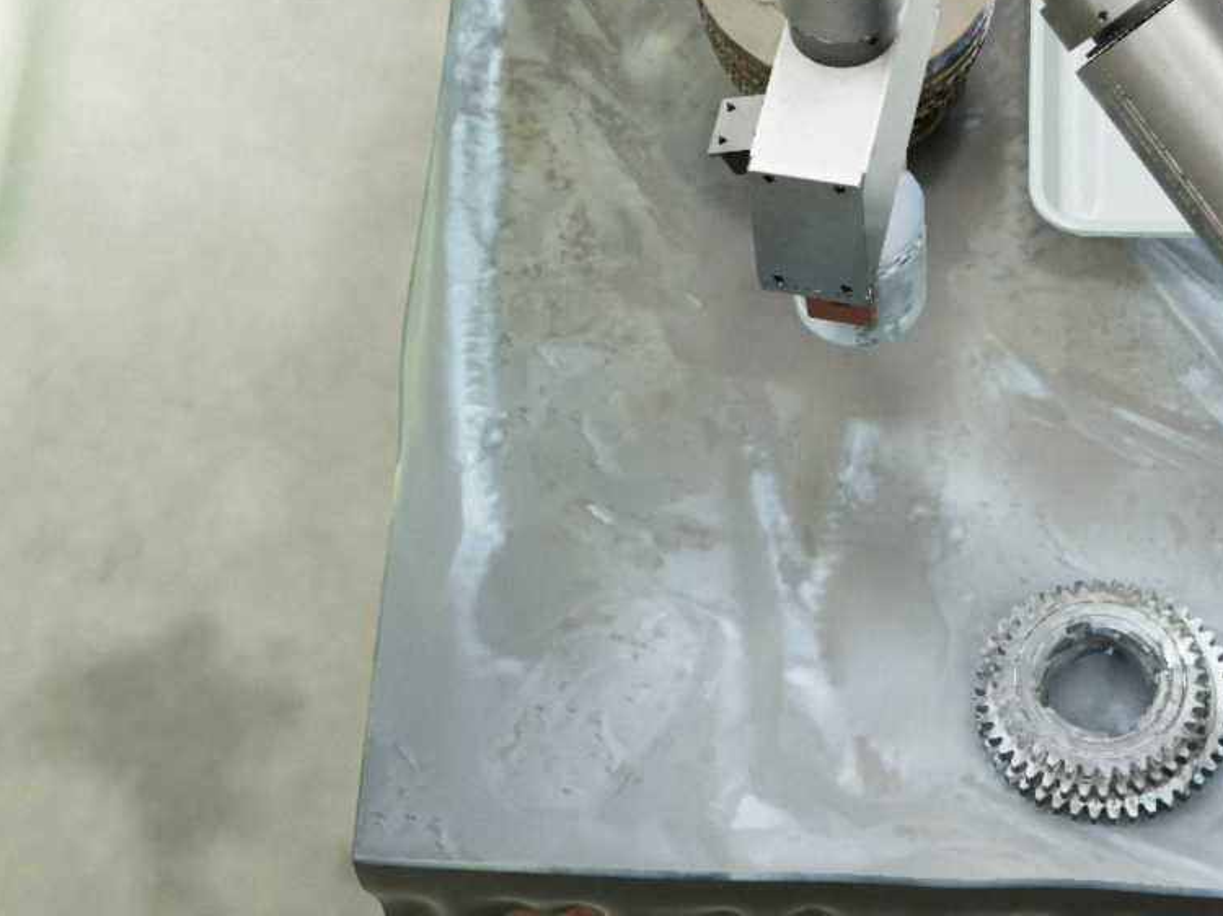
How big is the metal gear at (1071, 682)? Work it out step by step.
Real size: about 8.4 cm
Opposite edges: (993, 682), (1201, 682)
Size in pixels = 1201 - 993 = 208 px
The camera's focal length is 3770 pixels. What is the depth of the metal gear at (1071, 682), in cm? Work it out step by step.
Distance = focal length * real size / size in pixels = 3770 * 8.4 / 208 = 152.2 cm
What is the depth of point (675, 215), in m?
1.699
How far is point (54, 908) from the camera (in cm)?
227.5
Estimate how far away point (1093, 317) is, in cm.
165.5
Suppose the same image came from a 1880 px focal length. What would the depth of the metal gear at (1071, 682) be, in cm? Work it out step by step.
Distance = focal length * real size / size in pixels = 1880 * 8.4 / 208 = 75.9 cm
